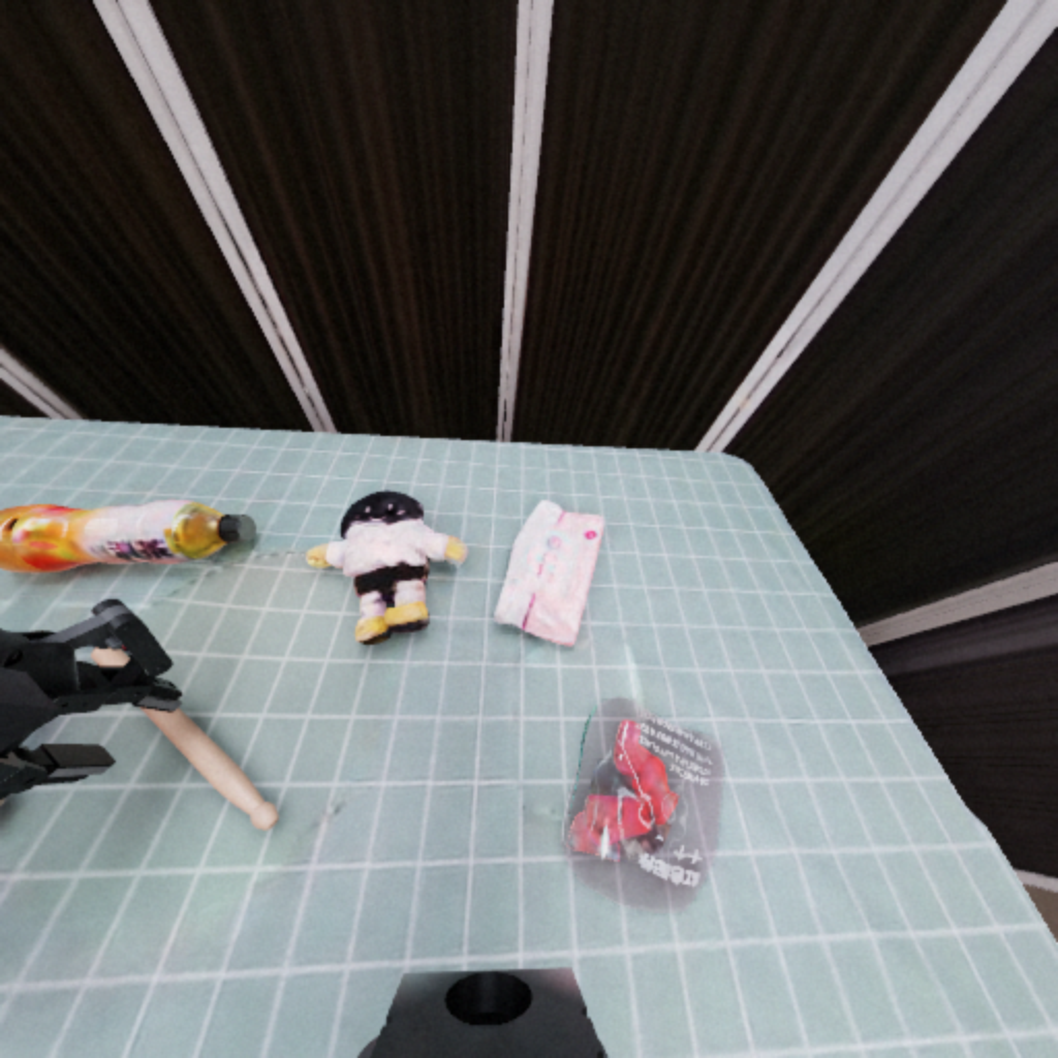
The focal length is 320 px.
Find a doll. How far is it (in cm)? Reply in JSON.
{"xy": [395, 538], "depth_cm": 35.7}
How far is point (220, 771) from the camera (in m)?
0.25
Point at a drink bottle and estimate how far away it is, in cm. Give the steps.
Position in the image: (46, 536)
Edges: (113, 506), (114, 564)
Apparent size = √((114 − 113)² + (564 − 506)²) = 58 px
Physical size ≈ 5.7 cm
Distance = focal length × physical size / apparent size = 320 × 5.7 / 58 = 31.4 cm
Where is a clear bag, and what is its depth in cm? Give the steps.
Position in the image: (674, 775)
Edges: (570, 788), (718, 824)
Apparent size = √((718 − 570)² + (824 − 788)²) = 152 px
Physical size ≈ 12.9 cm
Distance = focal length × physical size / apparent size = 320 × 12.9 / 152 = 27.2 cm
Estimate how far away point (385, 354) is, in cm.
78.4
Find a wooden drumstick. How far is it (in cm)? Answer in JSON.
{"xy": [224, 778], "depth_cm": 25.1}
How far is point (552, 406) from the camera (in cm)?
88.8
